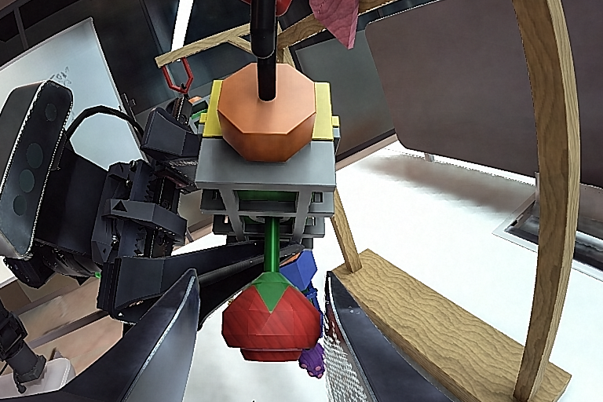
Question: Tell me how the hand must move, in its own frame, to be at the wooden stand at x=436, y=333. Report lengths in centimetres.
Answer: 16.0 cm right, 18.7 cm down, 9.7 cm forward

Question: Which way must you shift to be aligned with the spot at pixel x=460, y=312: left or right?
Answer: right

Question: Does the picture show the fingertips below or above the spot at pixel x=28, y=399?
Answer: above

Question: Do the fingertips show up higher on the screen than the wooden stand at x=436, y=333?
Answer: yes

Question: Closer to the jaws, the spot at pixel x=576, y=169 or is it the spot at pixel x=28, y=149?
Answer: the spot at pixel x=28, y=149

